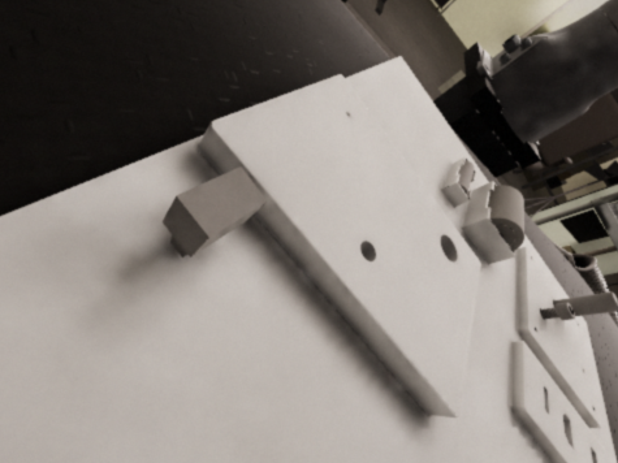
farther from viewpoint the small grey block at (204, 223) vs the grey peg at (596, 301) - the grey peg
depth of the thick grey cylinder at (509, 200) - 9 in
depth at the spot at (420, 312) - 5 in
distance from camera to the spot at (612, 319) - 18 in
distance from camera to the spot at (258, 7) - 7 in
the spot at (307, 312) or the spot at (163, 372) farther away - the spot at (307, 312)
the spot at (81, 278) or the spot at (322, 372) nearer camera - the spot at (81, 278)
dist the grey peg at (596, 301) to the thick grey cylinder at (509, 200) - 5 in
